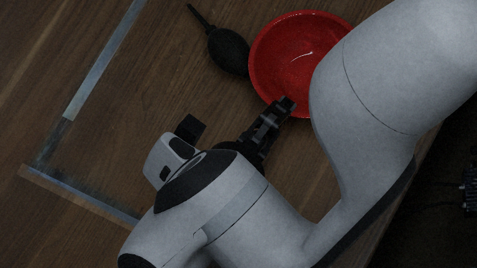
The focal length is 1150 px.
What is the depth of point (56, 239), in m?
1.540
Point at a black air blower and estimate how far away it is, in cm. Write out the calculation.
Pixel: (228, 53)
Edge pixels: (209, 55), (226, 28)
Span in the image = √((226 − 209)² + (55 − 28)²) = 32 px
True span ≈ 4.5 cm
Depth = focal length × true span ÷ span in the image = 1150 × 4.5 ÷ 32 = 161.7 cm
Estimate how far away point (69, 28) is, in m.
1.658
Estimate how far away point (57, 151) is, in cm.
158.7
